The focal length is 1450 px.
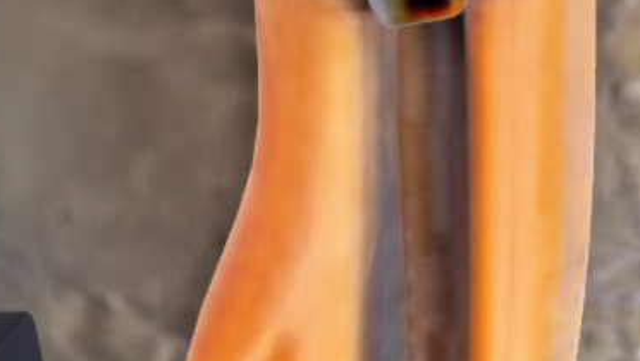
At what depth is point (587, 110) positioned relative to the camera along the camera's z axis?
0.14 meters

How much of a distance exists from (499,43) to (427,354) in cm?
4.1

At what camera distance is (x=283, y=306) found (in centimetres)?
15.3

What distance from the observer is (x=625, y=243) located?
6.71 inches

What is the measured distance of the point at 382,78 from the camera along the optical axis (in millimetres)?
142

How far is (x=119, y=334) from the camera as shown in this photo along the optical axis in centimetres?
18.3

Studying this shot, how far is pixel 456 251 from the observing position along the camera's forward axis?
155mm

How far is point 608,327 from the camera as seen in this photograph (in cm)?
17.7

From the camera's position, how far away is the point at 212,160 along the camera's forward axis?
0.17 metres

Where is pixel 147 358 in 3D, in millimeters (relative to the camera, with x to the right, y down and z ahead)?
(-22, 22, 185)

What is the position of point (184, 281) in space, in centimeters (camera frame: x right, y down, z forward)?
(-1.6, 1.2, 17.8)

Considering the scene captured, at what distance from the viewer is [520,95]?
0.14m

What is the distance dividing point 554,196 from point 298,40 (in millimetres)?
31

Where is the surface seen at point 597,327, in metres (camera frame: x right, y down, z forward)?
(0.034, 0.018, 0.177)
